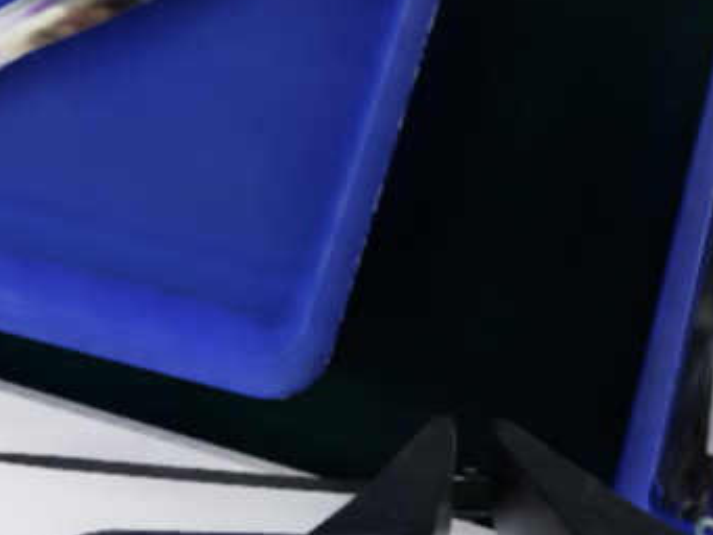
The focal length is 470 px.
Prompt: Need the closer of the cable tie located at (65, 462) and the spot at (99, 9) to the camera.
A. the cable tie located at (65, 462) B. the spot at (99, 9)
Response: A

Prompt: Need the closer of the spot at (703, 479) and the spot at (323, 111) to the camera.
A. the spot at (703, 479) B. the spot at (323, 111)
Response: A

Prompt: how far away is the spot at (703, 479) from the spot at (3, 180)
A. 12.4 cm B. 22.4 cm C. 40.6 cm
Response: B

